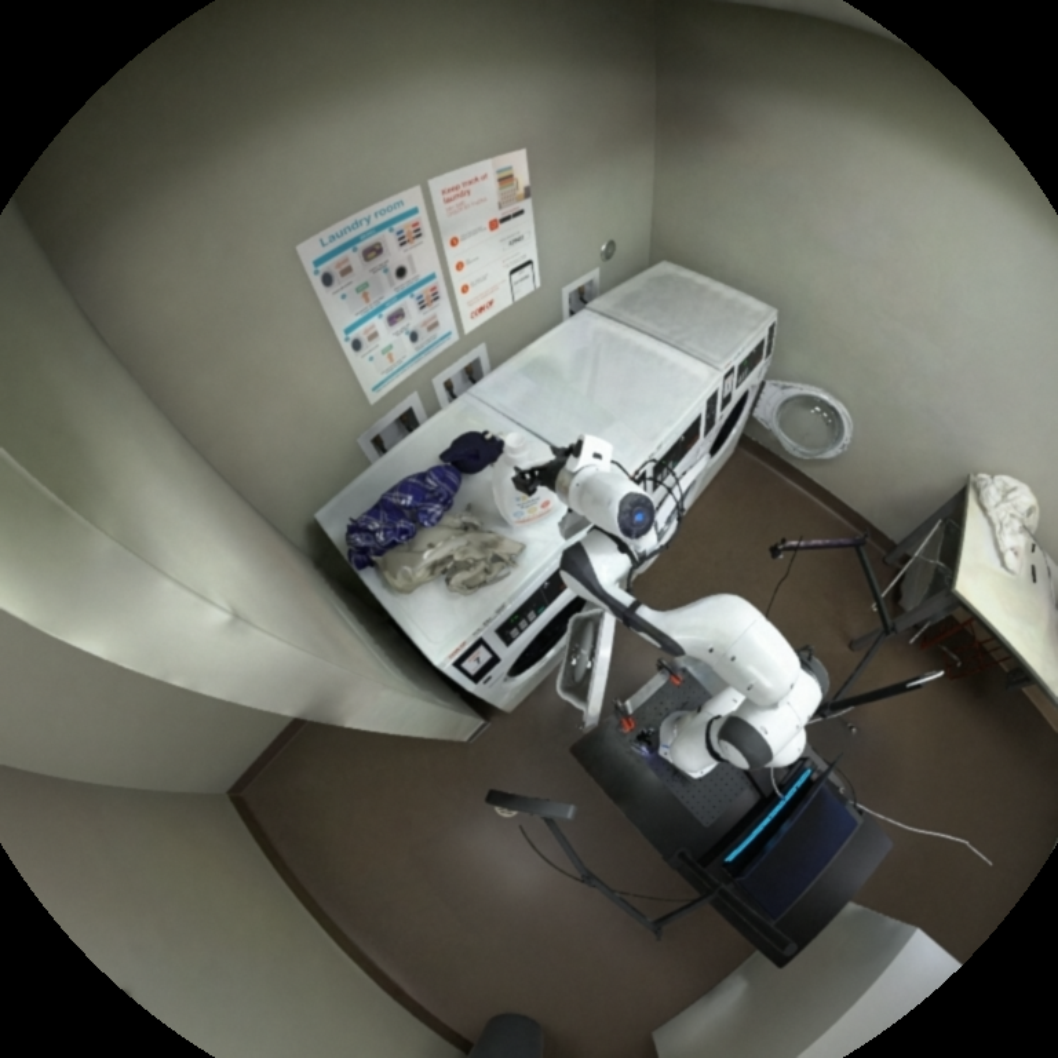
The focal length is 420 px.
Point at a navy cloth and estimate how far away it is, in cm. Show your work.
Location: (484, 445)
Endpoints: (466, 432), (483, 468)
Size in the image = sqrt((483 - 466)^2 + (468 - 432)^2) = 40 px
True size ≈ 11.9 cm
Distance = focal length * true size / size in the image = 420 * 11.9 / 40 = 125.0 cm
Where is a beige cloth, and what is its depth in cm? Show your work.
Location: (431, 547)
Endpoints: (392, 587), (498, 534)
Size in the image = sqrt((498 - 392)^2 + (587 - 534)^2) = 119 px
True size ≈ 30.9 cm
Distance = focal length * true size / size in the image = 420 * 30.9 / 119 = 109.1 cm
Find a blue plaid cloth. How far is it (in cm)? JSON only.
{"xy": [398, 528], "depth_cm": 102.0}
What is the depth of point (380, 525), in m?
1.051
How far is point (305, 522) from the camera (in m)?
1.340
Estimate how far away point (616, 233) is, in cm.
169.0
